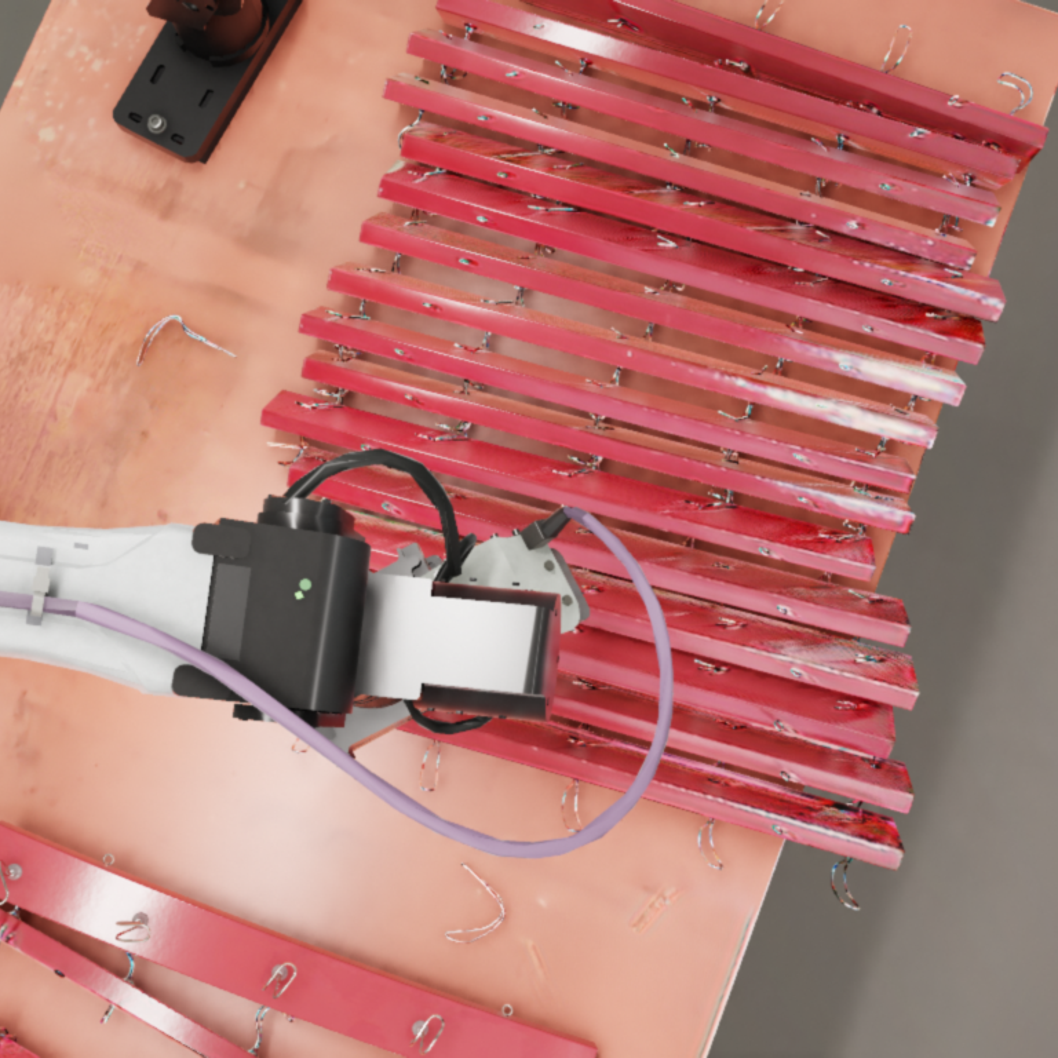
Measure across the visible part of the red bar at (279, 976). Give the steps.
Physical size ≈ 4.3 cm
Edge pixels: (268, 1006), (294, 938)
Apparent size = √((294 − 268)² + (1006 − 938)²) = 73 px
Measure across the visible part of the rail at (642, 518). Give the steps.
Physical size ≈ 40.3 cm
Edge pixels: (260, 422), (871, 576)
Apparent size = √((871 − 260)² + (576 − 422)²) = 630 px
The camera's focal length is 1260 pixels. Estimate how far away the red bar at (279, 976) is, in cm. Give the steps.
Depth = focal length × physical size ÷ apparent size = 1260 × 4.3 ÷ 73 = 74.2 cm
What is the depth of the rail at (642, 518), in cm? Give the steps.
Depth = focal length × physical size ÷ apparent size = 1260 × 40.3 ÷ 630 = 80.6 cm
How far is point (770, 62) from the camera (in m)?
0.85
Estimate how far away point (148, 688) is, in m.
0.45
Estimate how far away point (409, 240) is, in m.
0.84
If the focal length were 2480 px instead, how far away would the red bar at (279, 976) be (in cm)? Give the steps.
Depth = focal length × physical size ÷ apparent size = 2480 × 4.3 ÷ 73 = 146.1 cm
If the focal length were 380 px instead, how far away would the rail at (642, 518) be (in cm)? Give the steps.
Depth = focal length × physical size ÷ apparent size = 380 × 40.3 ÷ 630 = 24.3 cm
